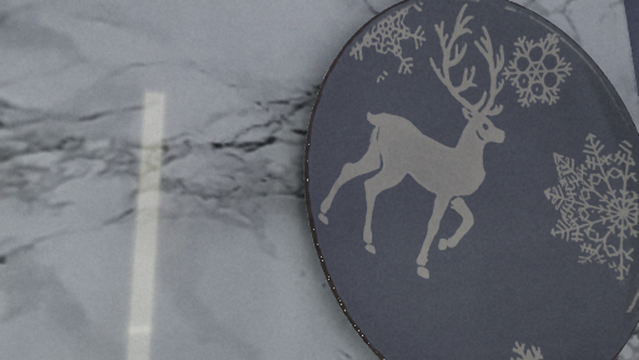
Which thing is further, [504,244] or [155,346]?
[504,244]

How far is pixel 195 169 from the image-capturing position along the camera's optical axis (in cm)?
18.6

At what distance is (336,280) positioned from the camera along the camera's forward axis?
0.17 meters

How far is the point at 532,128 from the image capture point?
240 millimetres

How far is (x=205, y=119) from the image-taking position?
19.1 centimetres

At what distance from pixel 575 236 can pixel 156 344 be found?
0.23 metres

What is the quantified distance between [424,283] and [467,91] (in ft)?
0.36

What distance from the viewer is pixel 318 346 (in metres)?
0.19

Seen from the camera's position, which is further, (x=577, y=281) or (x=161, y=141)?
(x=577, y=281)

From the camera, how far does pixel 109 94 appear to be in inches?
7.10

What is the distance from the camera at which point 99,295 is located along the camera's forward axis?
0.545 ft

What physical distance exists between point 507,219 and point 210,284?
16.1 cm

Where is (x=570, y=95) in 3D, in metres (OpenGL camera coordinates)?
(0.152, 0.051, -0.246)

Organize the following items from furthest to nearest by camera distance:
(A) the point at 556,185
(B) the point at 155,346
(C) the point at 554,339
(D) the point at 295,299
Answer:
(A) the point at 556,185 > (C) the point at 554,339 > (D) the point at 295,299 > (B) the point at 155,346

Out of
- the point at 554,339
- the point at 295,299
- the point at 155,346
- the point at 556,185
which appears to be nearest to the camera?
the point at 155,346

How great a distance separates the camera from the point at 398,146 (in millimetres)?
209

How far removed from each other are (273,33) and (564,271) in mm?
205

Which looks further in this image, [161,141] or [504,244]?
[504,244]

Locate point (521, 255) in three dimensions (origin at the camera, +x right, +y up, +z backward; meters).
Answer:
(0.110, -0.041, -0.222)

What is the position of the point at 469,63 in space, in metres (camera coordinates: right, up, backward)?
(0.085, 0.066, -0.231)

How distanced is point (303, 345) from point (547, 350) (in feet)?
0.41

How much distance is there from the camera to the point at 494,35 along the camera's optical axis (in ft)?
0.77

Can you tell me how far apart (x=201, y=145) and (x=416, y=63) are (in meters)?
0.12
